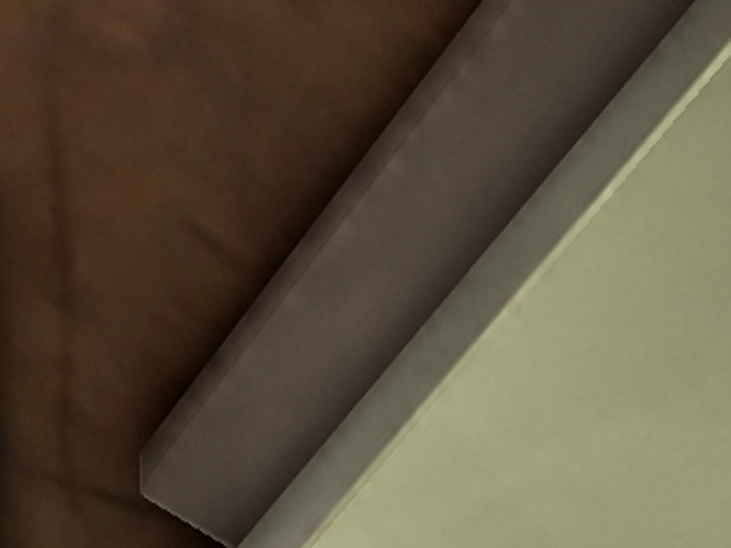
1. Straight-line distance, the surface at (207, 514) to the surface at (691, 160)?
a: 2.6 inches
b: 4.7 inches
a
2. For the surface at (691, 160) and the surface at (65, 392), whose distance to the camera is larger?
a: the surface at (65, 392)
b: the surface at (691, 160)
a
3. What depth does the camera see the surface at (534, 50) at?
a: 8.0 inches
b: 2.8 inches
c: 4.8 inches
a
